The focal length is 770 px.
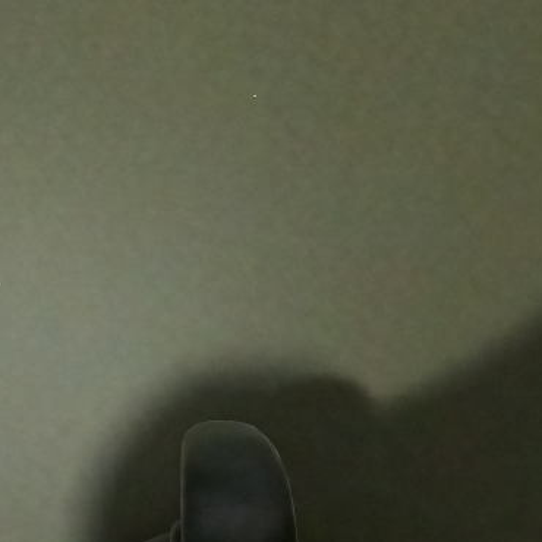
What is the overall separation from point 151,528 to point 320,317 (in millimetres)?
121

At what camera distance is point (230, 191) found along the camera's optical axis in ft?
1.141

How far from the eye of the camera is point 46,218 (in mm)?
340

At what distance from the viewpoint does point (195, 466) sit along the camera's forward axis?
16.6 cm

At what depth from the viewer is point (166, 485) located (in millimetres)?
334

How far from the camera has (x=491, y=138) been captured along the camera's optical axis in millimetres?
359

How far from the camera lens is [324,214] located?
0.350m

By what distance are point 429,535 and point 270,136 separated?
0.190 metres

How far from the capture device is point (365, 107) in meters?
0.356

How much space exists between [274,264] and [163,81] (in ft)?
0.315

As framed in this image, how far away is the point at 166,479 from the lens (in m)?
0.335

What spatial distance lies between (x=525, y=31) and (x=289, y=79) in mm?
105

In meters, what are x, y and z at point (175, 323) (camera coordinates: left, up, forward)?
(0.043, -0.023, 0.341)

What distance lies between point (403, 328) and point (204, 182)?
0.110 metres

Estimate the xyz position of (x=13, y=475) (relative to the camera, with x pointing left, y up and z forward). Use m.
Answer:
(0.115, -0.092, 0.329)

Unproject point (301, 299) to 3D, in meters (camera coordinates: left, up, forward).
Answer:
(-0.013, -0.013, 0.346)

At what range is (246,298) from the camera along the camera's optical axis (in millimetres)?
344

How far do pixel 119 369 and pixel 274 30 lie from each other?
0.166m
